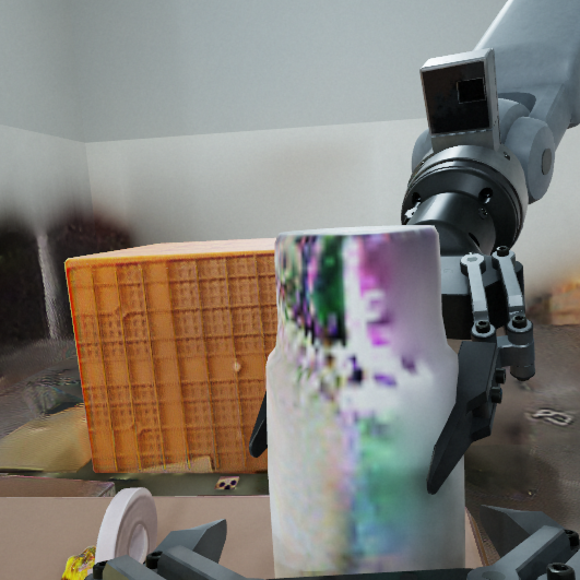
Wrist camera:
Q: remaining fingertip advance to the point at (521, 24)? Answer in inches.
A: 6.9
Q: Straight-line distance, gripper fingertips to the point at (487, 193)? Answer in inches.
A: 7.2
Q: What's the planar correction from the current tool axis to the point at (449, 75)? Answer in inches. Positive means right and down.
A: [2.4, -8.7]
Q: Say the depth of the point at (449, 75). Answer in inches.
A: 11.7
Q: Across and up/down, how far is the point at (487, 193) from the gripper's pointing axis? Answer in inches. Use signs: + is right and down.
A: [3.2, -6.0]
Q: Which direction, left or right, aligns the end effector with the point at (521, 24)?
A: right
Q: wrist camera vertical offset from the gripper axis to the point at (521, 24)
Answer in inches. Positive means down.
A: -13.2
